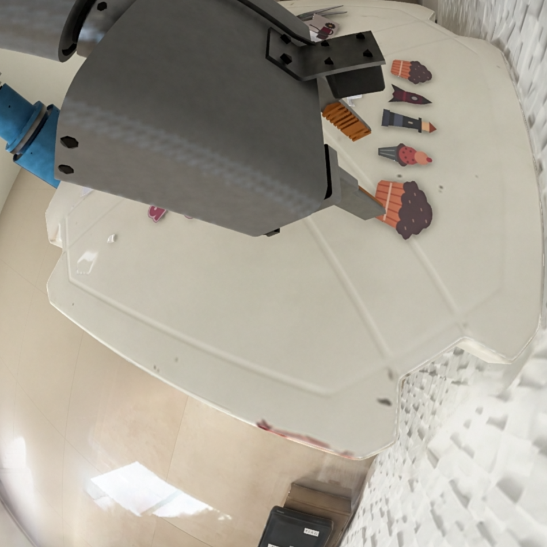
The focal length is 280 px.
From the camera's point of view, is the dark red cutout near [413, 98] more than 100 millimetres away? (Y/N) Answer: Y
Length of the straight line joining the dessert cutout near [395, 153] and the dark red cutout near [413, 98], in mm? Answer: 81 millimetres
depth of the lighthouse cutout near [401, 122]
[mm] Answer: 215 millimetres
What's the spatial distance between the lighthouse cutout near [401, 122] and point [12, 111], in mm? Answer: 684 millimetres
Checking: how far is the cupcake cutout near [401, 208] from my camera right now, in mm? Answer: 196 millimetres
